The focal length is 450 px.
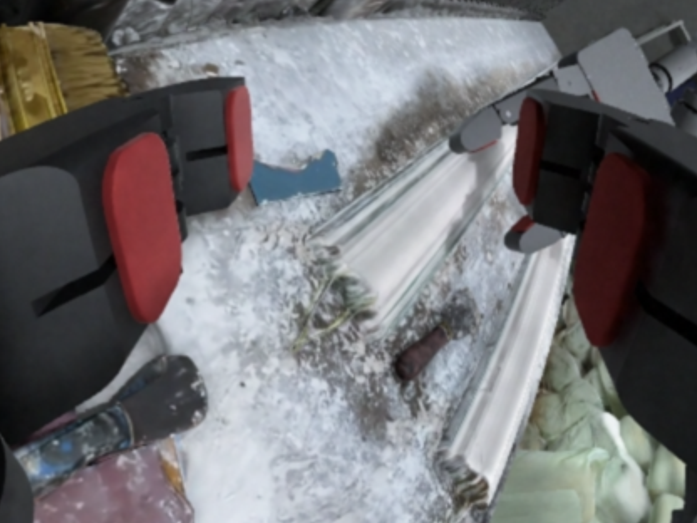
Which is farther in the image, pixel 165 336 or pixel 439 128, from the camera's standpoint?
pixel 439 128

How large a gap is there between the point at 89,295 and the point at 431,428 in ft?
1.442

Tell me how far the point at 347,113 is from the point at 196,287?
307 mm

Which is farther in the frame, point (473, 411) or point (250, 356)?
point (473, 411)

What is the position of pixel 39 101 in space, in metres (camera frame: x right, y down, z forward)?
(-0.160, -0.083, 0.183)

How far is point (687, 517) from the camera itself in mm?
288

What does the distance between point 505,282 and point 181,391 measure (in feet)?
1.750

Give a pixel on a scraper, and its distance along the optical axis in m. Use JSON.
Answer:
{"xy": [413, 361], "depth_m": 0.432}

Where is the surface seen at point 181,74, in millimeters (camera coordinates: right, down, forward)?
(-154, -173, 370)

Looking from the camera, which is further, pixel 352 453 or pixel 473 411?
pixel 473 411

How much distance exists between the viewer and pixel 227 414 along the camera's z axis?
30.3cm

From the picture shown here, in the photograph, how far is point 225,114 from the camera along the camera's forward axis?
12.7 centimetres

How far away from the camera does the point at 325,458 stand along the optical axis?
34.7cm

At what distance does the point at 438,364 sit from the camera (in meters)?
0.488

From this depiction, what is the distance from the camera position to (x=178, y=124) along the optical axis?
11.9cm

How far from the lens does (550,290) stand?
71.5 cm

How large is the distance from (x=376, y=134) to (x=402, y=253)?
7.22 inches

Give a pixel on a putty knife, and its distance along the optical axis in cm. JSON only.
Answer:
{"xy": [148, 408], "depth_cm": 25.5}

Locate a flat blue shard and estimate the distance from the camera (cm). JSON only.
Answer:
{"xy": [268, 190], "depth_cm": 39.6}

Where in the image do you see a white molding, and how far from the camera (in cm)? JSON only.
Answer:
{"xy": [402, 215], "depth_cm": 49.5}

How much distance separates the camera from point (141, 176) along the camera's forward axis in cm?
7.4
